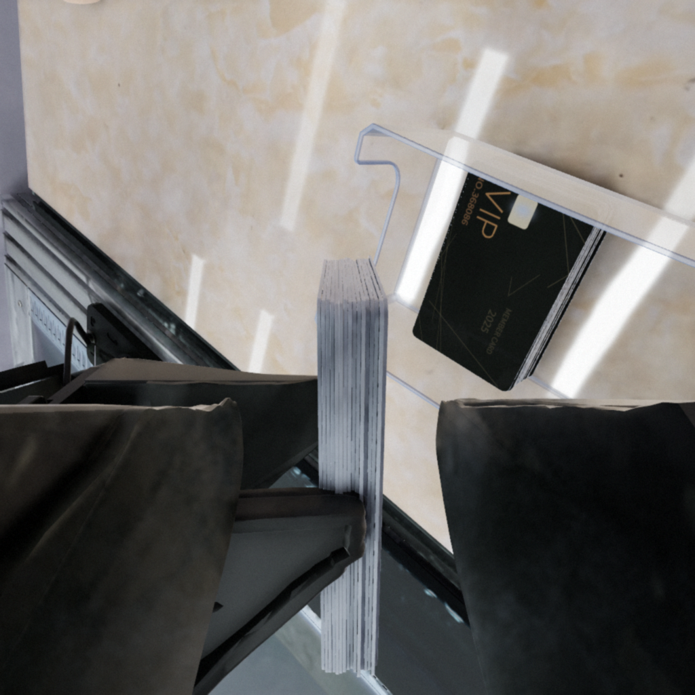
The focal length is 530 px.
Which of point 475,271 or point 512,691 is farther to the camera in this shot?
point 475,271

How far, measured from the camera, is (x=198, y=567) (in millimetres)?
65

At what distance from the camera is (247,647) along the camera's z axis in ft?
0.338

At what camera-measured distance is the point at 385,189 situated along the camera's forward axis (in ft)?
0.910

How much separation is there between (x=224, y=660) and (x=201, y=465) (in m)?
0.060

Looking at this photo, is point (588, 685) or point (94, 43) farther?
point (94, 43)

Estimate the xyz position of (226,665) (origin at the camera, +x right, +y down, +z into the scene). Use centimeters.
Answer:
(-2.4, 6.3, 10.3)

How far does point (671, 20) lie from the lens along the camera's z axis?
184 millimetres

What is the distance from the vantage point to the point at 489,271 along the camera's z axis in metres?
0.223

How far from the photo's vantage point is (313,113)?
0.293 metres

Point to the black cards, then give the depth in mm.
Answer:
(565, 303), 223 mm

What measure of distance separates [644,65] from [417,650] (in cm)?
35.8

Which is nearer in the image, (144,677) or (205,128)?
(144,677)

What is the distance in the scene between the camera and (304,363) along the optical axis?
0.357 meters

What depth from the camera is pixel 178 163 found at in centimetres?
38.2

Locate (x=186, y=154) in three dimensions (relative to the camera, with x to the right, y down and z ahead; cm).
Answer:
(-11.5, -13.7, 37.4)

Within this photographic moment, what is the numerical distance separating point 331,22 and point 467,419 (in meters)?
0.269

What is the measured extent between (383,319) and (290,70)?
257 millimetres
